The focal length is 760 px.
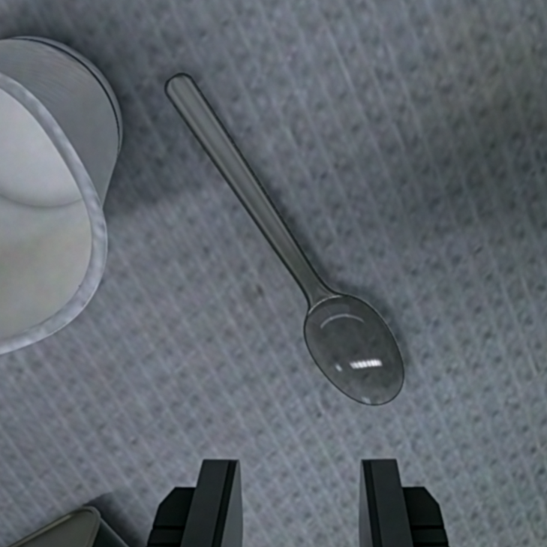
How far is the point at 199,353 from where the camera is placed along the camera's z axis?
28.0cm

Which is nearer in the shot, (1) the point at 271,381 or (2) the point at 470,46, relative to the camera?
(2) the point at 470,46

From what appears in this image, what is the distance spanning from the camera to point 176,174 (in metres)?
0.253

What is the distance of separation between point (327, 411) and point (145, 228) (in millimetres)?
97

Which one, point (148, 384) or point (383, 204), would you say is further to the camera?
point (148, 384)

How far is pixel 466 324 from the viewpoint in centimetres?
27.0

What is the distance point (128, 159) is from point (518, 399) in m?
0.166

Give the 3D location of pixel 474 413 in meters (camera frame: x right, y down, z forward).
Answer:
(0.076, 0.053, 0.285)

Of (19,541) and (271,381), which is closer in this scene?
(271,381)

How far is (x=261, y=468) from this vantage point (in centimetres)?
29.9

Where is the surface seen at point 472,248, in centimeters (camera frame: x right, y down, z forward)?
(6.8, -0.9, 25.8)

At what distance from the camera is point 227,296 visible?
0.270 meters

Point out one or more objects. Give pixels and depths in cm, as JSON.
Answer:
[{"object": "spoon", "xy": [335, 339], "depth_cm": 27.2}]

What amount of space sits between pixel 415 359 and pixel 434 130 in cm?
8.5

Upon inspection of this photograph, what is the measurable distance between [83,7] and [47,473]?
0.581 feet

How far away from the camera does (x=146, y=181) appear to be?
0.254 meters

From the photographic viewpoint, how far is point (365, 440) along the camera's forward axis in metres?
0.292

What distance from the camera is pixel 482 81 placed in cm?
23.5
